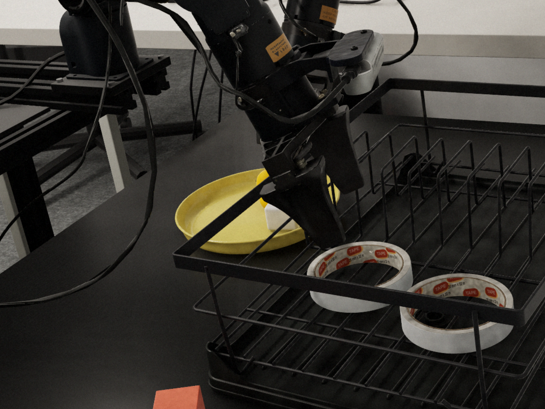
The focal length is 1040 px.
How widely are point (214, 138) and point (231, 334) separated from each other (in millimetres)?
563

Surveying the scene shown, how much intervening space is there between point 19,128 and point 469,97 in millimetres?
1539

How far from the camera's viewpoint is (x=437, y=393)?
807 millimetres

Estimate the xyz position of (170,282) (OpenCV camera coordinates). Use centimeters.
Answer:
(-10.5, 7.9, 106.2)

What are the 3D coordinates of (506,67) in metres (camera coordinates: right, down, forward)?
(0.600, -0.353, 2.657)

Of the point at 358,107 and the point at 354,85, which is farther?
the point at 358,107

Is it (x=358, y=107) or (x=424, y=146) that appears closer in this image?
(x=358, y=107)

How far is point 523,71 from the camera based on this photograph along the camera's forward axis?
2.637m

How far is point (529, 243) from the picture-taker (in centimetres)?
90.8

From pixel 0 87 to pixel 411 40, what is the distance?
1.902 ft

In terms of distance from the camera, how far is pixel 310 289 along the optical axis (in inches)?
30.20

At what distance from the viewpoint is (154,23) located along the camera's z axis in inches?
65.05

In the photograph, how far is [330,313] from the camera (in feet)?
3.072

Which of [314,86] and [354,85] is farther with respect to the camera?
[314,86]

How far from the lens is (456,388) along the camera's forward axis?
2.653 feet

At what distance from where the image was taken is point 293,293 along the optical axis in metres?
0.974

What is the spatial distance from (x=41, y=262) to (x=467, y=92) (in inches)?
19.59
